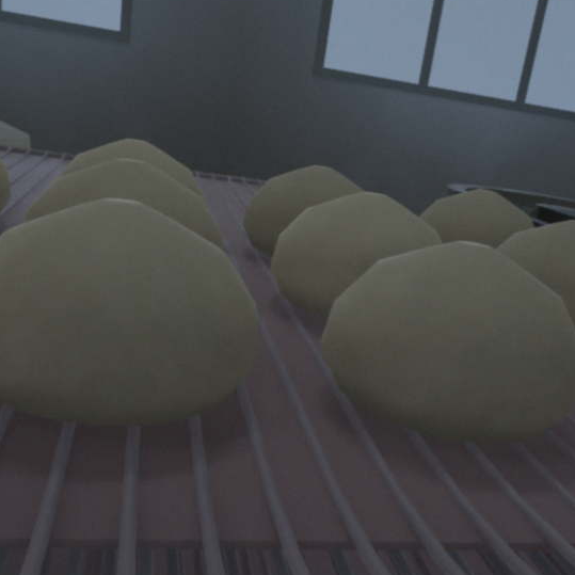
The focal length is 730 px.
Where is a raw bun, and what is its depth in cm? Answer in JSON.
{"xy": [153, 328], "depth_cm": 15.3}
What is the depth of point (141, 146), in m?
0.34
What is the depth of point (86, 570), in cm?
22.7
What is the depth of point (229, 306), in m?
0.17
